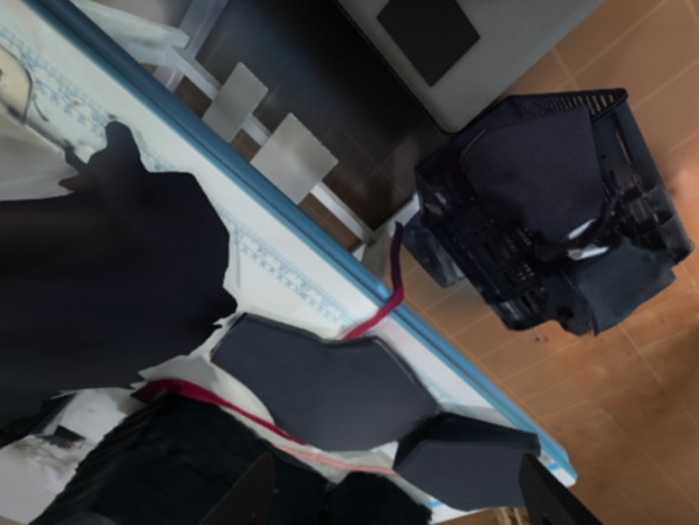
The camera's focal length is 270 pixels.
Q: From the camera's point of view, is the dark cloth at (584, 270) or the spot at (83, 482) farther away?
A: The dark cloth at (584, 270).
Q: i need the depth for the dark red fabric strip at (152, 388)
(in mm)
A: About 407 millimeters.
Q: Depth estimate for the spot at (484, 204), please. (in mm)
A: About 432 millimeters.
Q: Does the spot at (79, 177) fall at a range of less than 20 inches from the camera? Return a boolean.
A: True
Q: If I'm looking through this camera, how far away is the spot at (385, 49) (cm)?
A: About 61.0 centimeters.
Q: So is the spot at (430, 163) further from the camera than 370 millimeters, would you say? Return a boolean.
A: True
